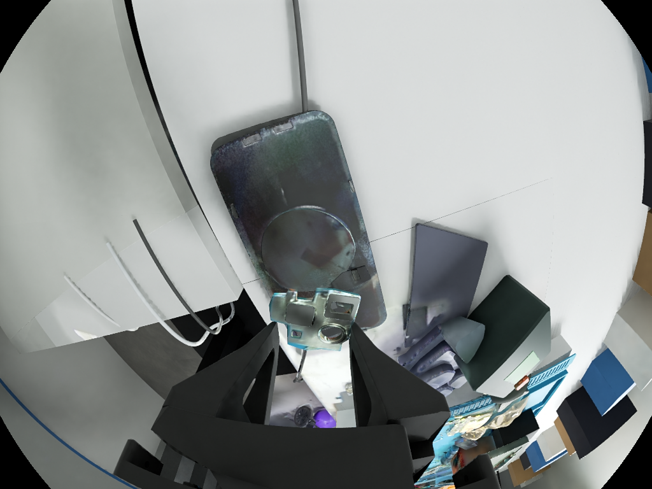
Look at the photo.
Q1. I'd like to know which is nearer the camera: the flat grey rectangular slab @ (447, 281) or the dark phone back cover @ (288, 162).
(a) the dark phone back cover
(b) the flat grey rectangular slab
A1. (a)

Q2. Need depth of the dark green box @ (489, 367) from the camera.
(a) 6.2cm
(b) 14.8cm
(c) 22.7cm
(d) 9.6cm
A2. (b)

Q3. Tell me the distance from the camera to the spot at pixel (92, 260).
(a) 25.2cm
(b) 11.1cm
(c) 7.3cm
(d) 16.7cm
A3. (d)

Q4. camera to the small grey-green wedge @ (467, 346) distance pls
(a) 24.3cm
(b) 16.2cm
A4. (b)

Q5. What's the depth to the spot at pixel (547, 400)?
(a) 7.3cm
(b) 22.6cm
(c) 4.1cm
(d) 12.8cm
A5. (b)

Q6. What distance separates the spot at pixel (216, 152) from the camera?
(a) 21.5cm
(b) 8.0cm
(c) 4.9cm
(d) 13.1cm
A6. (d)

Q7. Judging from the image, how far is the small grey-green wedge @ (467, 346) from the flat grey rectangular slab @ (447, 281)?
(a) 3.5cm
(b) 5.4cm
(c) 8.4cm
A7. (b)

